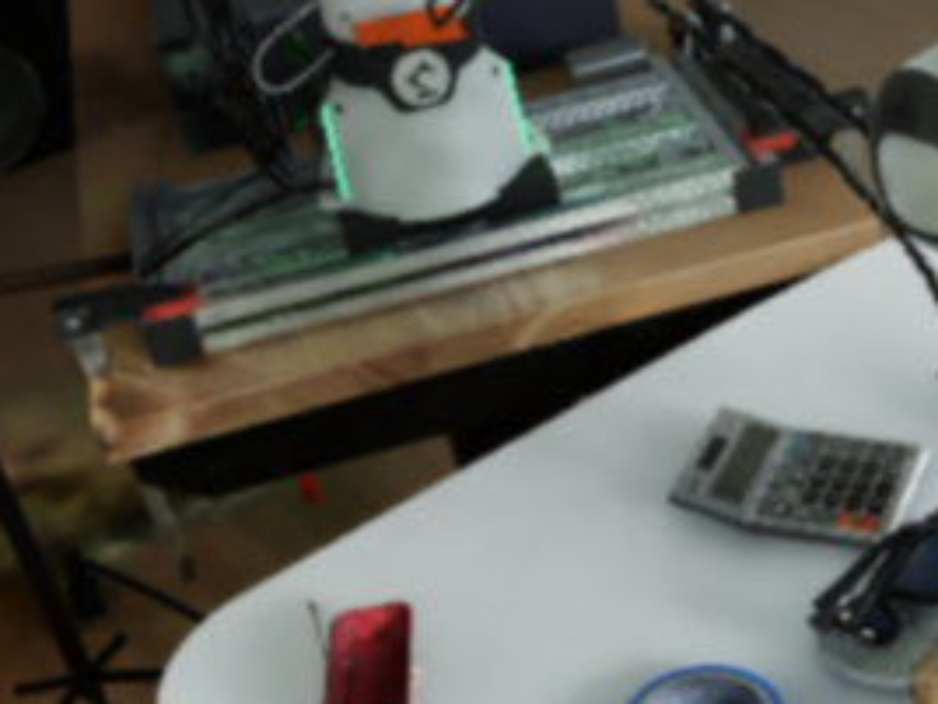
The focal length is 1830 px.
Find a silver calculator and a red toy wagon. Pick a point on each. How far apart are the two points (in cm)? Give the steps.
Silver calculator: at (764, 457), depth ≈ 117.9 cm
Red toy wagon: at (355, 667), depth ≈ 106.5 cm
Gap across the image ≈ 27.3 cm
Depth gap = 117.9 − 106.5 = 11.4 cm
Total distance = √(gap across the image² + depth gap²) = √(27.3² + 11.4²) = 29.6 cm
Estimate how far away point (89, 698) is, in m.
2.23
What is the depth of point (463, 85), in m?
1.37
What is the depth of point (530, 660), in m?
1.08
